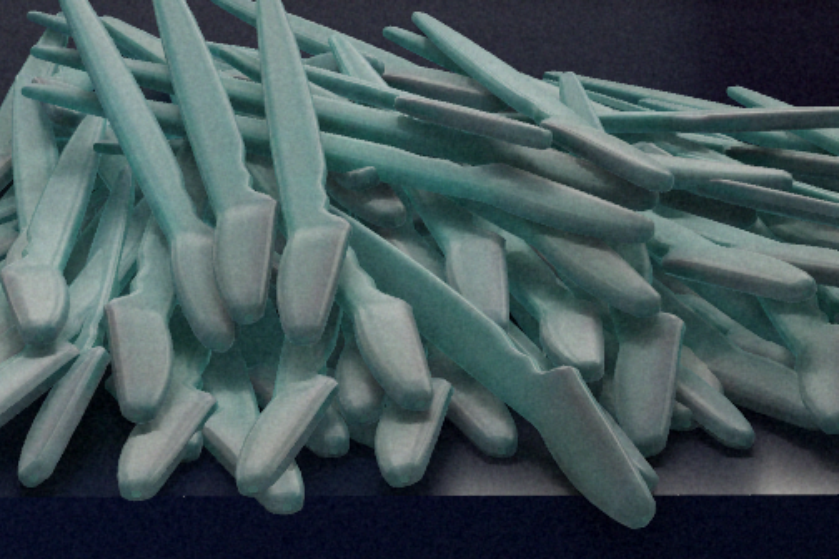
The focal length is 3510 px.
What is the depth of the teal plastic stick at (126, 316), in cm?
69.1
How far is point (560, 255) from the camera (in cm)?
69.0
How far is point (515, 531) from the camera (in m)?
0.635
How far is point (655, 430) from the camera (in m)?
0.648
